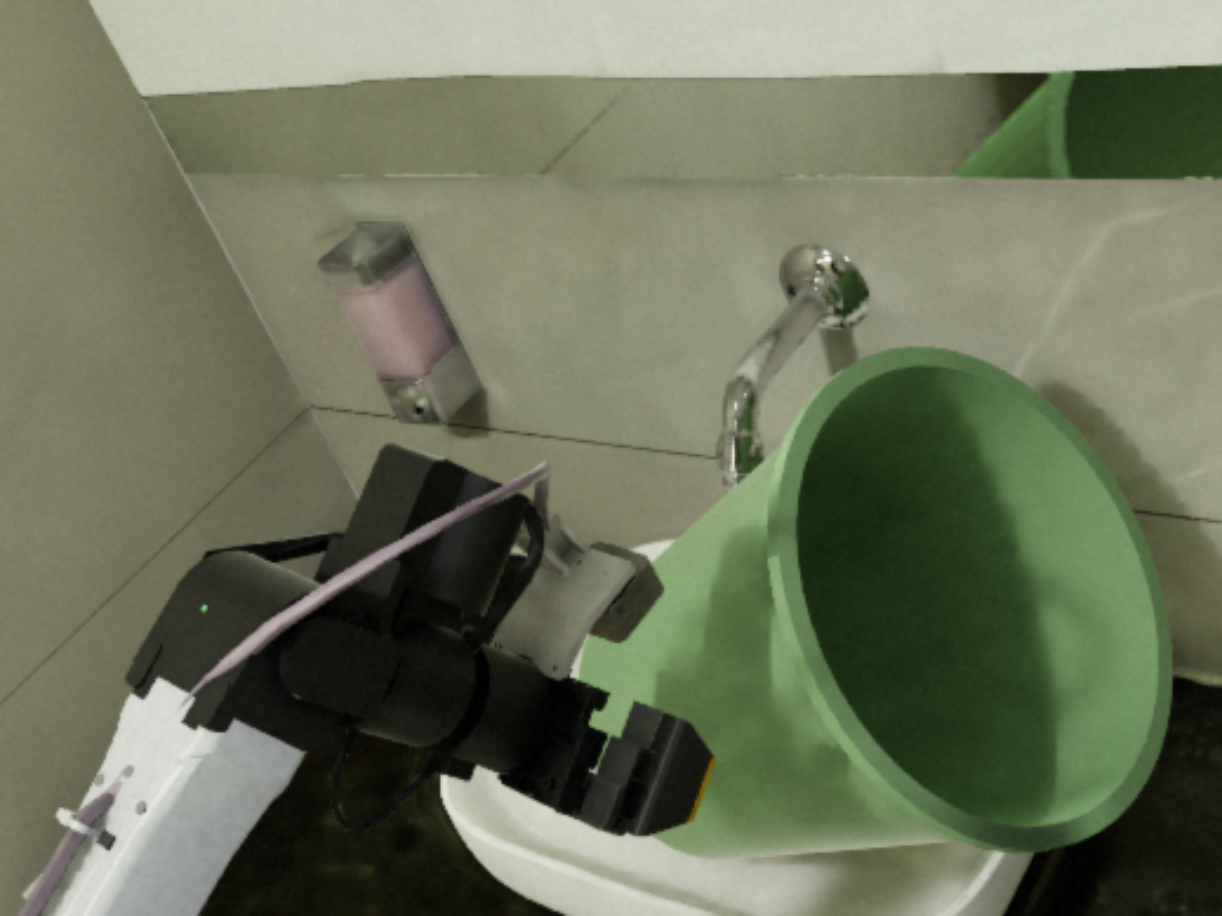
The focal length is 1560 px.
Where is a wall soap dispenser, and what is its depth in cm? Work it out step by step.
Position in the image: (406, 337)
Opposite edges: (360, 342), (442, 301)
Size in the image = √((442 - 360)² + (342 - 301)²) = 92 px
Actual size ≈ 8.0 cm
Distance from the camera = focal length · actual size / size in the image = 1560 · 8.0 / 92 = 135.7 cm
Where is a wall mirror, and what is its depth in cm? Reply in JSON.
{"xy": [401, 135], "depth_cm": 123.5}
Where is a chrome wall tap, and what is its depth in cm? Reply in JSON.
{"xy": [815, 274], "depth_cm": 110.1}
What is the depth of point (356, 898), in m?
1.277
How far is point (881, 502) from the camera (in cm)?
109.1
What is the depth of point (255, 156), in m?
1.350
